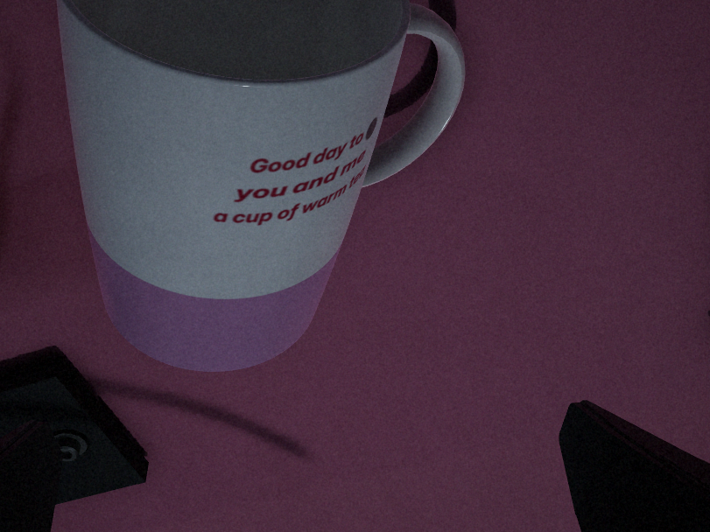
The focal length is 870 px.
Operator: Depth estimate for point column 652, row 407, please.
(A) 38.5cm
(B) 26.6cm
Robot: A
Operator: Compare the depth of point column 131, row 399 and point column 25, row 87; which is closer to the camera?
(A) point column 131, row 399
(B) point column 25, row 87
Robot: B
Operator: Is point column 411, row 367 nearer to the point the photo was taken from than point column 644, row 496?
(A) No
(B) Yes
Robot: A
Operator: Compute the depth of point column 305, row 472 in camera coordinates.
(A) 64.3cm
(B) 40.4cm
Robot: B
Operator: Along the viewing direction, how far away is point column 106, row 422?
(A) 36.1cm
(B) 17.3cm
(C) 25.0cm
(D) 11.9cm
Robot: A
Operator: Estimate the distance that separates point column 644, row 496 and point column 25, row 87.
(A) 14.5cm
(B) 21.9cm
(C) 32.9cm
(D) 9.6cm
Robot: B
